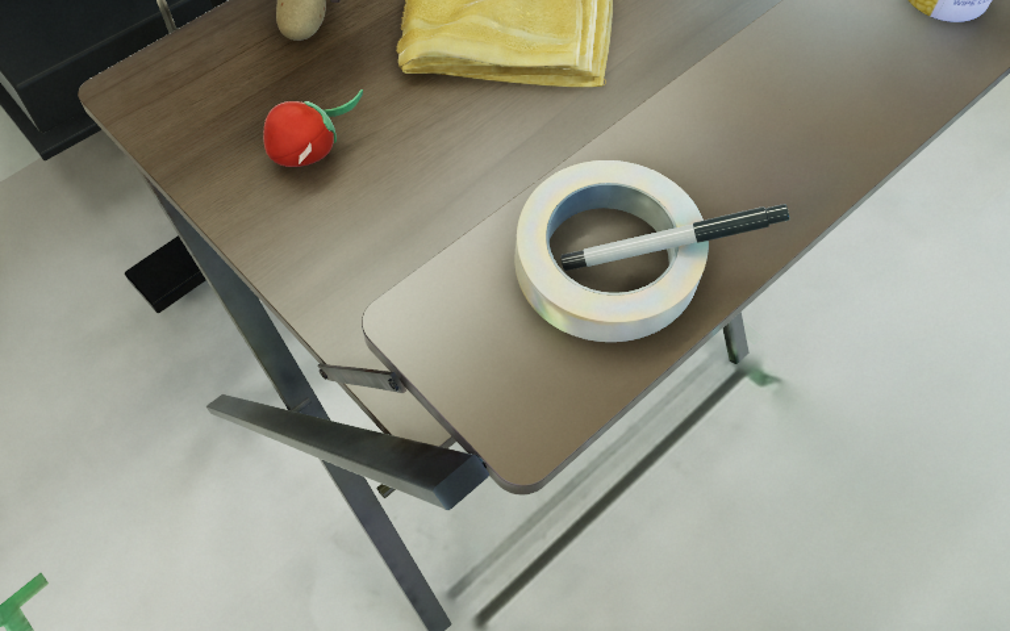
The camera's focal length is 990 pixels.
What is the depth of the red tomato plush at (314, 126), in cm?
73.8
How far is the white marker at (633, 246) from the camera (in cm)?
56.8
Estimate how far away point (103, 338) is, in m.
1.509
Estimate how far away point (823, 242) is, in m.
1.614
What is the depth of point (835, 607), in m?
1.326
